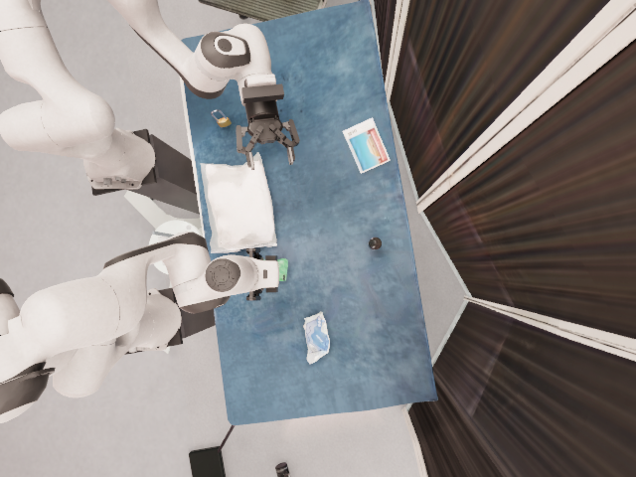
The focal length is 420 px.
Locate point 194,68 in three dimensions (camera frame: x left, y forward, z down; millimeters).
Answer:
(284, 962, -391)

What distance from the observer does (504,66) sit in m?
0.771

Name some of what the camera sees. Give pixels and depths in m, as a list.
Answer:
- black square slab (201,465): 1.921 m
- white plastic bag (222,176): 1.243 m

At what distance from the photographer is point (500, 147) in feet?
2.834

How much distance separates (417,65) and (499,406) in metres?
1.020

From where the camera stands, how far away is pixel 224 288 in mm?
854

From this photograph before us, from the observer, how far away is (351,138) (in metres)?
1.256

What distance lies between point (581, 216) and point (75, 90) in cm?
104.8

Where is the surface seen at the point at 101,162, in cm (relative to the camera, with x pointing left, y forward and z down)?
(57.9, 112.4, -20.4)

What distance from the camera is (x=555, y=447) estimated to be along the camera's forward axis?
81.7cm

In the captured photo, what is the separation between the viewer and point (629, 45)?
1.539 feet

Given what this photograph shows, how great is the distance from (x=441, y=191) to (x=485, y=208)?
302mm

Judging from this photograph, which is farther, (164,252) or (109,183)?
(109,183)

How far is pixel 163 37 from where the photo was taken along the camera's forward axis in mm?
970

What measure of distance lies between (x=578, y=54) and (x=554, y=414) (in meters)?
0.705

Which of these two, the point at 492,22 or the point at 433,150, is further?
the point at 433,150

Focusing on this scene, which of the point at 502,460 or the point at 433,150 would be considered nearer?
the point at 502,460

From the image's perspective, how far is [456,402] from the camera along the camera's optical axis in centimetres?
138.2
